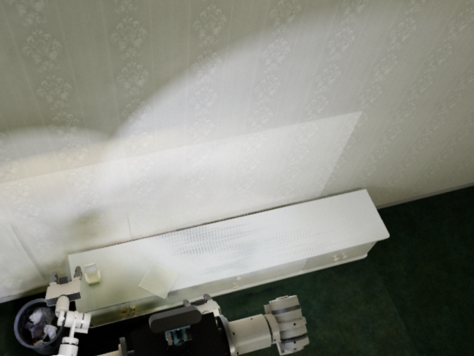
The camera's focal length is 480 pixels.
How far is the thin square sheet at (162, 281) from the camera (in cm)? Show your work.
Real span ≈ 16.0 cm
Edges: (145, 273), (172, 286)
Span in the image = sqrt((172 - 145)^2 + (286 - 273)^2) = 30 px
Depth = focal length * real span / span in the image = 480 * 16.0 / 30 = 256.0 cm
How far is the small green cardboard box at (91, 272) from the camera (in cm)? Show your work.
Real span ≈ 11.2 cm
Edges: (89, 263), (94, 284)
Span in the image = sqrt((94 - 89)^2 + (284 - 263)^2) = 22 px
Depth = focal length * real span / span in the image = 480 * 11.2 / 22 = 244.4 cm
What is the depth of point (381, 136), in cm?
251.1
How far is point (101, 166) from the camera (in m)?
2.03
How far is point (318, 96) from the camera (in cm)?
205.7
